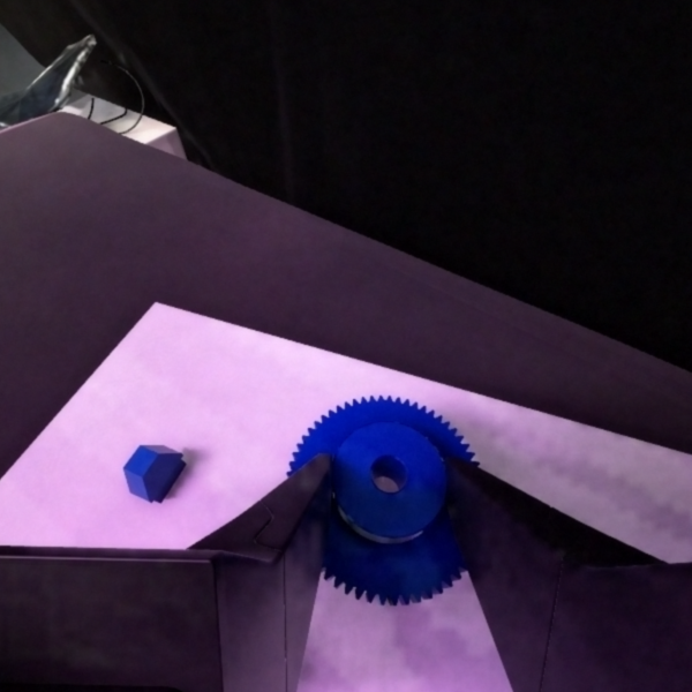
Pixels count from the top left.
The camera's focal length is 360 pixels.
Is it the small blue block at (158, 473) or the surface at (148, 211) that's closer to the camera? small blue block at (158, 473)
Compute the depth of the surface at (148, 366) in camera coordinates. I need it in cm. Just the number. 19.4
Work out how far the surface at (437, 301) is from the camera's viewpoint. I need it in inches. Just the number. 9.2
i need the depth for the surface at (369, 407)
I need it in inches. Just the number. 5.0
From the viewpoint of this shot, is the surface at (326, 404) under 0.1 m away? no
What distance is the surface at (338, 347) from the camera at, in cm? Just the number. 21.0
